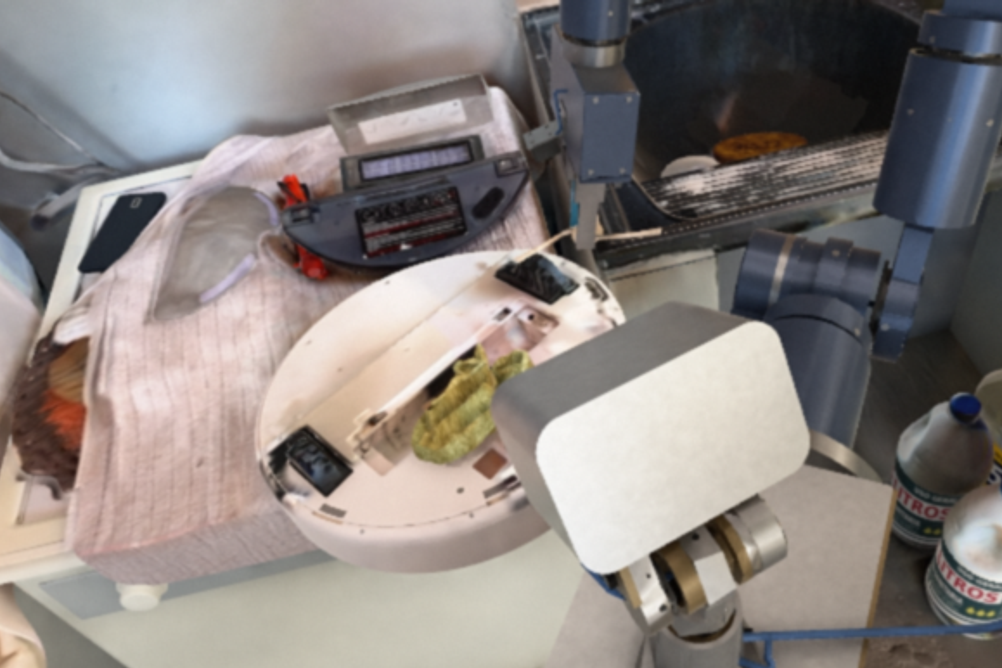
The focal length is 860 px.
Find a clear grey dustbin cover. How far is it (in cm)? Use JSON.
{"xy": [426, 109], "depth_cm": 111.1}
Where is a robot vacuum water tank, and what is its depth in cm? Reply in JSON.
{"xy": [488, 184], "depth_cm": 101.4}
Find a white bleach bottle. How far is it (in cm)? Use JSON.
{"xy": [987, 552], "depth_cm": 135.3}
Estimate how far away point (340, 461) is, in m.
0.734
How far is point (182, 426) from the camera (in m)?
0.884
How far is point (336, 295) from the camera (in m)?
0.987
